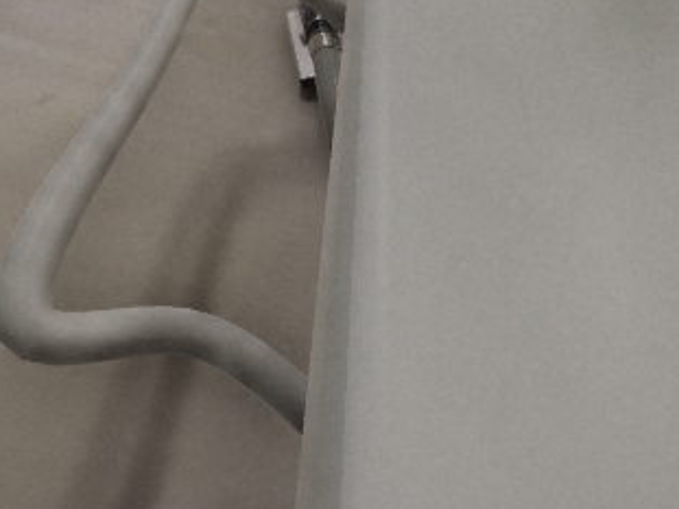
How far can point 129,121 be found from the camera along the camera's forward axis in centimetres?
6.7

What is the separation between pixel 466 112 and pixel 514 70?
1.2cm

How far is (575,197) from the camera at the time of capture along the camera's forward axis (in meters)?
0.046

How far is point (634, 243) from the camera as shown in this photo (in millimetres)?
44

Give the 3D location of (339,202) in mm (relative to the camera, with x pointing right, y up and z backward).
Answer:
(0, 5, -45)

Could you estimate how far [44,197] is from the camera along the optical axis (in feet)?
0.182

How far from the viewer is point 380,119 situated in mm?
47

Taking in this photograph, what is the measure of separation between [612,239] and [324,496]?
32mm

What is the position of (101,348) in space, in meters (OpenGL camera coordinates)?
(-0.026, -0.009, -0.054)

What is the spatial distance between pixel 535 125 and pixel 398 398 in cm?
3.4

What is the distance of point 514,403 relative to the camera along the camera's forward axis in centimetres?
3.4

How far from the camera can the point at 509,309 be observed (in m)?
0.038

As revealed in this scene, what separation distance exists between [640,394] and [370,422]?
1.9 centimetres

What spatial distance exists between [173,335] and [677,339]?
1.92 inches

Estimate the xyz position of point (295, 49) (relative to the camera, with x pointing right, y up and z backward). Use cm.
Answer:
(-1.4, 6.3, -14.0)

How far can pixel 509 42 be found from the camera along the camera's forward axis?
0.060 meters

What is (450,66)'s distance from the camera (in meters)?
0.054
